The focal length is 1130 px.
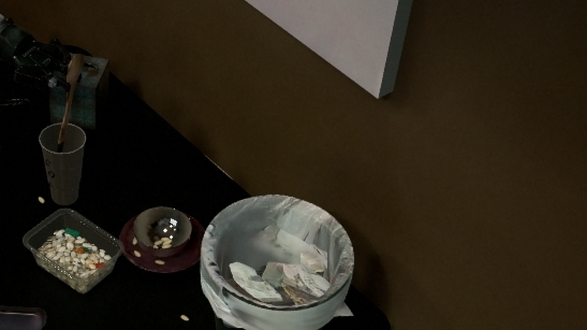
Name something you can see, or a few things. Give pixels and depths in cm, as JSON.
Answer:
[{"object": "bowl", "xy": [150, 230], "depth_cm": 241.5}, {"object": "tall cup", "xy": [63, 194], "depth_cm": 243.5}, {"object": "clear plastic container", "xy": [33, 239], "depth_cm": 231.5}, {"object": "light brown wooden spoon", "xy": [75, 61], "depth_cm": 218.9}, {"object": "trash bin", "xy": [264, 227], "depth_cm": 217.0}]

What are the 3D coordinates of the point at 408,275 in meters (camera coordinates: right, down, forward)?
(0.226, 0.217, 2.228)

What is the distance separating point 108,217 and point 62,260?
189 millimetres

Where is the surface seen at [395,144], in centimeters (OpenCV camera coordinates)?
(18.8, -3.8, 209.6)

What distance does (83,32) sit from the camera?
9.387 feet

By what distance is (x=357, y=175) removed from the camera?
7.291 ft

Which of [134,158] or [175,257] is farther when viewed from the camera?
[134,158]

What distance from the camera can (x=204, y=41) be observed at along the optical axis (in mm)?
2448

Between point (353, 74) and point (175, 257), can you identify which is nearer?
point (353, 74)

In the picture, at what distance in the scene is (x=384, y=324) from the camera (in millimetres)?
2323

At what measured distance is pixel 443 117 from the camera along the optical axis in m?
1.967

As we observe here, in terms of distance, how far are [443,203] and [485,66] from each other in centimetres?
31.9

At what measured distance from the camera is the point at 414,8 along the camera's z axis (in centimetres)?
191.3

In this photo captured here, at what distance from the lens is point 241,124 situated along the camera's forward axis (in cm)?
246.7

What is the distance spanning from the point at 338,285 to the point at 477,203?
283mm

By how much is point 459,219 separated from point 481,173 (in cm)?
12.6

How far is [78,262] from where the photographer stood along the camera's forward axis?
2.317 m

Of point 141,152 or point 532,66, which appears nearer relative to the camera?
point 532,66
